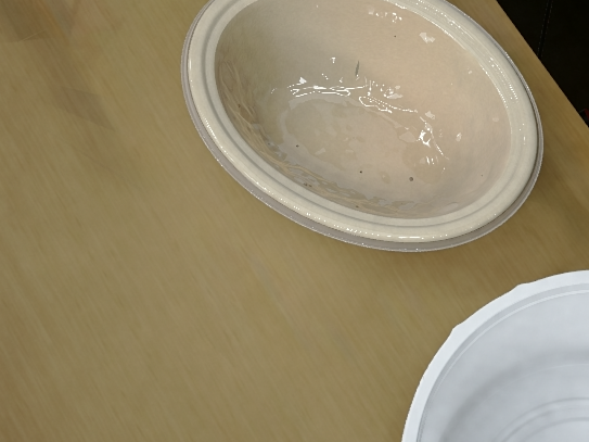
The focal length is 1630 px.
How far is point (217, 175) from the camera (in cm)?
100.8
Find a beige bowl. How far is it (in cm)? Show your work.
Position in the image: (323, 97)
Opposite edges: (193, 22), (530, 191)
Size in the image = √((530 - 193)² + (191 - 22)²) = 377 px
True size ≈ 22.3 cm
Distance from the camera = focal length · true size / size in the image = 1630 · 22.3 / 377 = 96.4 cm
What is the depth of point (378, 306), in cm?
97.9
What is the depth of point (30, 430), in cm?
93.7
